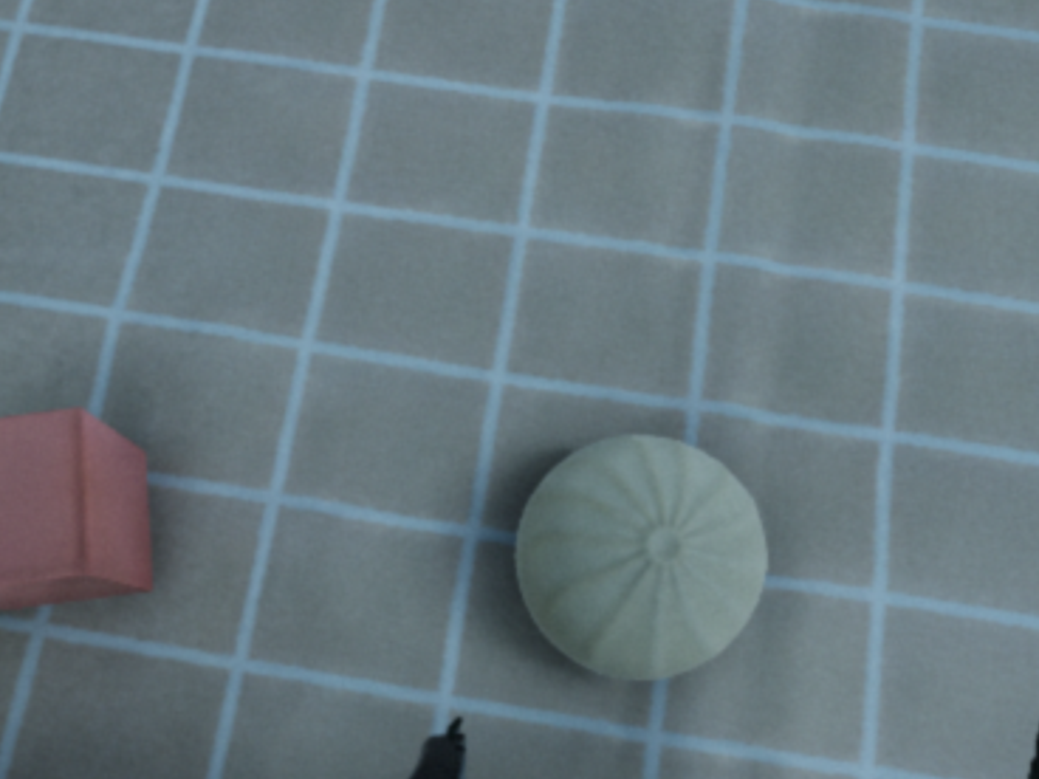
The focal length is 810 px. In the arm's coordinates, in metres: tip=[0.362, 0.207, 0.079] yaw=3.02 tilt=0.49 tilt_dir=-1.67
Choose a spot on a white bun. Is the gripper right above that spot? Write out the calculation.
White bun: pixel (642, 526)
Going straight down, the gripper lands at: (646, 731)
Offset right in the image ~ -0.007 m
Offset up in the image ~ 0.039 m
Image right, in the arm's axes = (cos(yaw), sin(yaw)) = (cos(3.02), sin(3.02)) = (-0.993, 0.121)
Image up, in the arm's axes = (-sin(yaw), cos(yaw)) = (-0.121, -0.993)
Move = offset right * image right + offset up * image up = -0.007 * (-0.993, 0.121) + 0.039 * (-0.121, -0.993) = (0.002, -0.040) m
Goal = tip + move = (0.362, 0.207) + (0.002, -0.040) = (0.364, 0.167) m
Length of the move = sqrt(0.002**2 + (-0.040)**2) = 0.040 m
Lined up (within 0.02 m)? 0.040 >= 0.02, so no
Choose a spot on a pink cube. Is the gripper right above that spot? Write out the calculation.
Pink cube: pixel (88, 532)
Going straight down, the gripper lands at: (646, 731)
Offset right in the image ~ -0.112 m
Offset up in the image ~ 0.044 m
Image right, in the arm's axes = (cos(yaw), sin(yaw)) = (cos(3.02), sin(3.02)) = (-0.993, 0.121)
Image up, in the arm's axes = (-sin(yaw), cos(yaw)) = (-0.121, -0.993)
Move = offset right * image right + offset up * image up = -0.112 * (-0.993, 0.121) + 0.044 * (-0.121, -0.993) = (0.106, -0.057) m
Goal = tip + move = (0.362, 0.207) + (0.106, -0.057) = (0.468, 0.150) m
Length of the move = sqrt(0.106**2 + (-0.057)**2) = 0.120 m
Lined up (within 0.02 m)? 0.120 >= 0.02, so no
